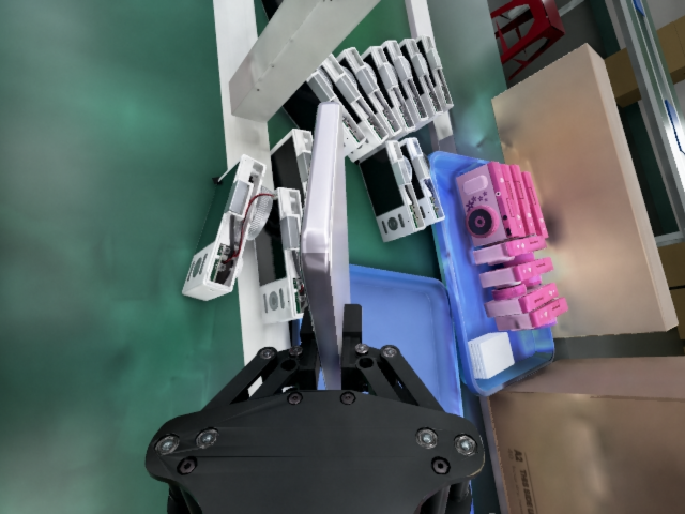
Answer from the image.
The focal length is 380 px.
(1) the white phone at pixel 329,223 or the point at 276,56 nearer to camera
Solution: The white phone at pixel 329,223
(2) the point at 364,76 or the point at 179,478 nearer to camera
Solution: The point at 179,478
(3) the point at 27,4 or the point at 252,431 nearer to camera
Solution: The point at 252,431
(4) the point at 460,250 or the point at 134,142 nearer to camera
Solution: The point at 134,142
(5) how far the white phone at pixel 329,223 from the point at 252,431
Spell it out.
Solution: Six centimetres
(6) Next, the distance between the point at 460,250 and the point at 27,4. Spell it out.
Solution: Fifty-four centimetres
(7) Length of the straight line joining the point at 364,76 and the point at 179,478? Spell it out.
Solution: Forty-five centimetres
